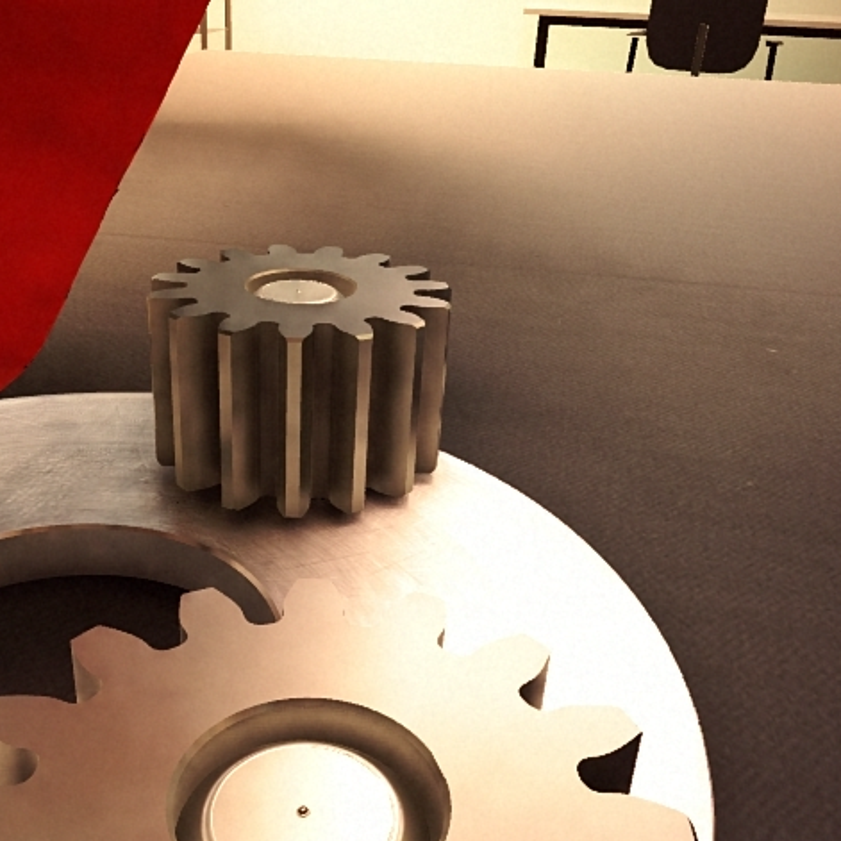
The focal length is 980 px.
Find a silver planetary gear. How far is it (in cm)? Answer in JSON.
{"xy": [365, 354], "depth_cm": 12.1}
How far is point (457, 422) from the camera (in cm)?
18.0
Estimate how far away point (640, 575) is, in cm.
13.7
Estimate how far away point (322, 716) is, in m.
0.062
